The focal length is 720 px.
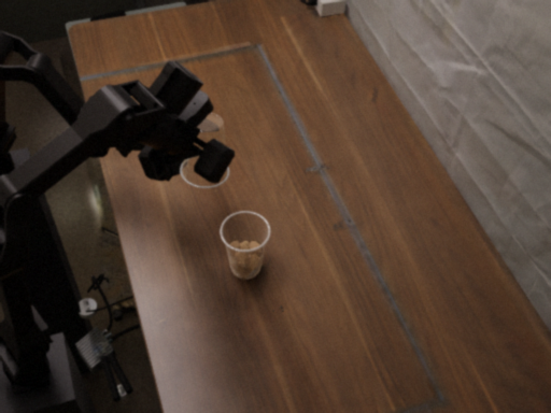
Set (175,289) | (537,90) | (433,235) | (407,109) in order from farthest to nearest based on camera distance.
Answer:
(407,109) → (433,235) → (175,289) → (537,90)

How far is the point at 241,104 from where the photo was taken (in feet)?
5.739

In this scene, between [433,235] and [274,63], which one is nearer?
[433,235]

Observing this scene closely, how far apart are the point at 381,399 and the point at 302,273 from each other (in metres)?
0.298

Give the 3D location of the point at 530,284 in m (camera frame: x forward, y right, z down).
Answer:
(1.412, 0.499, 0.153)

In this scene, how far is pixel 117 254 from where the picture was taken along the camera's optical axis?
2.519 meters

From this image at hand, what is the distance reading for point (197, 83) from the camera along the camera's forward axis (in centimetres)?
105.1

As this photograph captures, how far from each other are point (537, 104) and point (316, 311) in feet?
1.816

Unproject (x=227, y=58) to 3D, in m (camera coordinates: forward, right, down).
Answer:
(1.854, -0.123, -0.381)

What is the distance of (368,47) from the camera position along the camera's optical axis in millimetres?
1897

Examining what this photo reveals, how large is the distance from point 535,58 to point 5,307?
96.1cm

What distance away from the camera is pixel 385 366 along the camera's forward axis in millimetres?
1328

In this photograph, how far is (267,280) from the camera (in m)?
1.438

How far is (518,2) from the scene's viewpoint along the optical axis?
1230 millimetres

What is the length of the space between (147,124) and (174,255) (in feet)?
1.635

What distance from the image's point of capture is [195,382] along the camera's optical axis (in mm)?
1299

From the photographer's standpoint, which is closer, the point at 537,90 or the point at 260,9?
the point at 537,90

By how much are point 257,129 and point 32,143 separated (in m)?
1.460

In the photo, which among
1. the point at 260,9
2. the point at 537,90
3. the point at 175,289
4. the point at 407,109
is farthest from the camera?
the point at 260,9

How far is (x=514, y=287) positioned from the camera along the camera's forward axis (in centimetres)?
144.2

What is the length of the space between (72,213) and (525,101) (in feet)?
5.925

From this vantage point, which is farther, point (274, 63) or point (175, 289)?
point (274, 63)

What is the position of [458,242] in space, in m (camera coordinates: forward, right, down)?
(1.508, 0.384, 0.076)
